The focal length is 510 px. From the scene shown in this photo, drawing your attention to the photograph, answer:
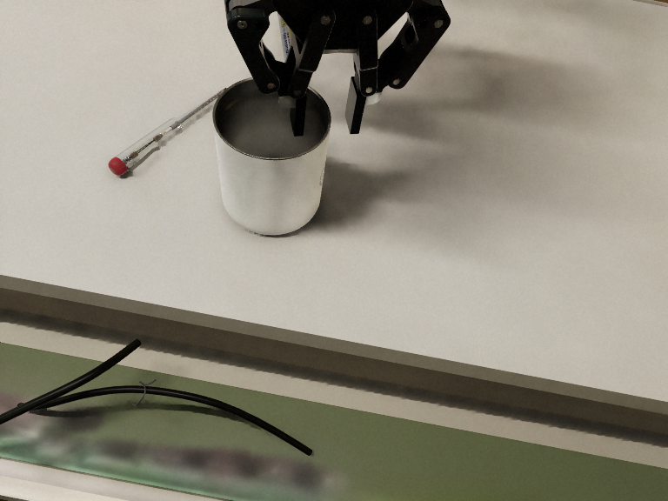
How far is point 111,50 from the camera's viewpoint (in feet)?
1.714

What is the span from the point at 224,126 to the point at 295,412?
261mm

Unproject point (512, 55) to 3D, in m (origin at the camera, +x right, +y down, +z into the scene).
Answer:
(0.206, -0.226, 0.593)

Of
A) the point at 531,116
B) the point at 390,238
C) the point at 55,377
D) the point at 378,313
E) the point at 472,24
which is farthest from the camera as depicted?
the point at 472,24

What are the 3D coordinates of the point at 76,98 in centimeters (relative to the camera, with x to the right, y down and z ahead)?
(-24.1, -14.3, 48.2)

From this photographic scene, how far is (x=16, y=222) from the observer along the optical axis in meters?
0.405

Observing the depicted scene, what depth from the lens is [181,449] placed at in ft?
1.460

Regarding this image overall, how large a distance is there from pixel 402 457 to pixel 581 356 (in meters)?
0.179

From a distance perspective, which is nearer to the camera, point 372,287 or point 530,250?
point 372,287

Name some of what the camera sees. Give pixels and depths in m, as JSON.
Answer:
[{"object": "small clear screwdriver", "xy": [135, 150], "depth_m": 0.437}]

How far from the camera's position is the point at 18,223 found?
40.4 centimetres

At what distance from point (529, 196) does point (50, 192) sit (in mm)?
420

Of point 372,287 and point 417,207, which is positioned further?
point 417,207

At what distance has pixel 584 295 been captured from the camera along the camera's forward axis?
42.7cm

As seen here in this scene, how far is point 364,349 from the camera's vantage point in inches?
15.36

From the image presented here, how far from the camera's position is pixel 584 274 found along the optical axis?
1.438ft

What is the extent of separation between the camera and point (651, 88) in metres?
0.588

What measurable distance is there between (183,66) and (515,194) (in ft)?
1.153
